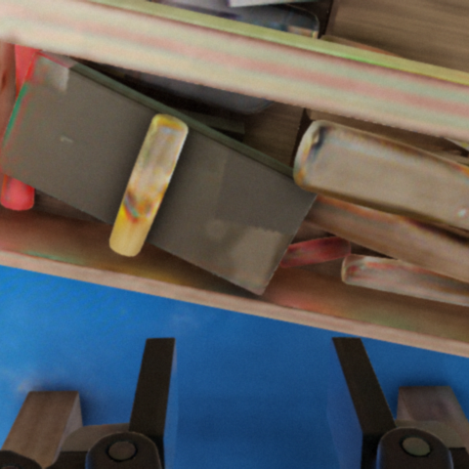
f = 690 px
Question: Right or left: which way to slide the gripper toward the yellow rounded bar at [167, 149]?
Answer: left

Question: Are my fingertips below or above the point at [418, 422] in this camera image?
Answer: above

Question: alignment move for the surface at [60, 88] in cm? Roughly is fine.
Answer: left by 8 centimetres, then up by 4 centimetres

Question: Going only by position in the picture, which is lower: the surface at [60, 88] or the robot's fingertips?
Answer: the robot's fingertips

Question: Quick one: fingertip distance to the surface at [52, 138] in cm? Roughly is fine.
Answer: 21 centimetres

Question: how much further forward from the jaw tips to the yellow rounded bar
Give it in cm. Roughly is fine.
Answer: 17 centimetres

